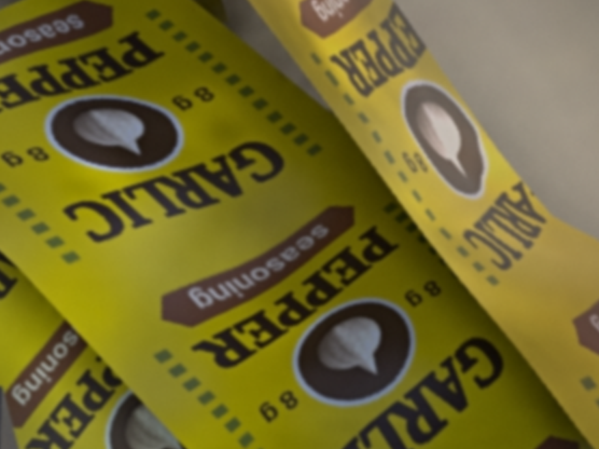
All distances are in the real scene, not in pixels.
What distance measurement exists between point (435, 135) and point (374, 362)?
35 millimetres

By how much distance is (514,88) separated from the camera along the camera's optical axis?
1.802 ft

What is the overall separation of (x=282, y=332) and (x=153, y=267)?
19 millimetres

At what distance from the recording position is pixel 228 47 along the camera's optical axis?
1.714 feet

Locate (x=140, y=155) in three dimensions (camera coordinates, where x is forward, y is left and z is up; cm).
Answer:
(50.9, 2.0, 0.9)

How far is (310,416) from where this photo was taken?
1.579 ft

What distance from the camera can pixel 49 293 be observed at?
0.492 meters

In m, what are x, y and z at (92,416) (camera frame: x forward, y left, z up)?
(0.520, 0.027, -0.025)

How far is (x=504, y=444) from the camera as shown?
0.474 metres

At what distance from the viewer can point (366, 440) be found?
0.479 metres

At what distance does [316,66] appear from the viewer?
18.98 inches

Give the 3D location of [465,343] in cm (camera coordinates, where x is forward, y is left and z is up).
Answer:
(48.0, -2.0, -1.4)

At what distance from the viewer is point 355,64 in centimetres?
49.4

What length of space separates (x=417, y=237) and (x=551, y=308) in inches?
1.02

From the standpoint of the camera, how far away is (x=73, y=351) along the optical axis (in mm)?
526

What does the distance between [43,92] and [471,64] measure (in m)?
0.068

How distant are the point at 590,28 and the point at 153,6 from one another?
0.211ft
